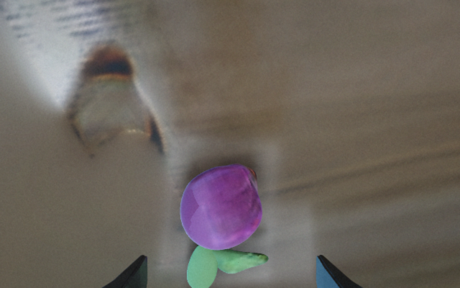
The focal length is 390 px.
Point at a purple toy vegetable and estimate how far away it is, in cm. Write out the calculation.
Location: (228, 209)
Opposite edges: (184, 230), (260, 220)
Apparent span = sqrt((260 - 184)^2 + (230 - 220)^2) = 77 px
True span: about 4.6 cm
Distance = focal length * true span / apparent span = 390 * 4.6 / 77 = 23.3 cm
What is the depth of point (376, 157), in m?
0.252
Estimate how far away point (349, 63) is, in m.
0.227
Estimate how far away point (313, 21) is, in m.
0.217
